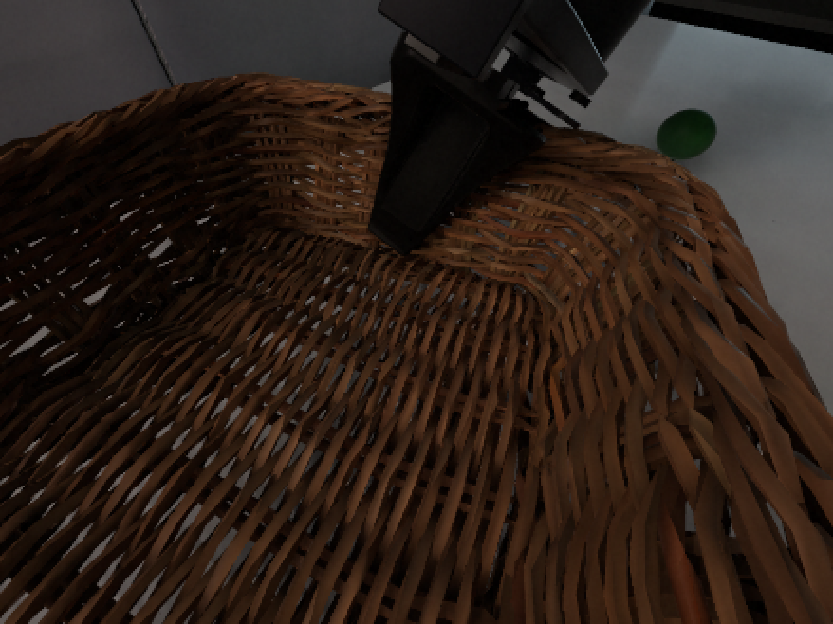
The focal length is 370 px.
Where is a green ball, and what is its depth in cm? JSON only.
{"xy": [693, 129], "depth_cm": 31.2}
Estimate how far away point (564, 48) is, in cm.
8.0
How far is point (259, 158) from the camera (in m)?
0.167
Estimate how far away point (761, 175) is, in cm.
33.3
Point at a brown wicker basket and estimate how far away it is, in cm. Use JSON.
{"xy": [608, 569], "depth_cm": 5.8}
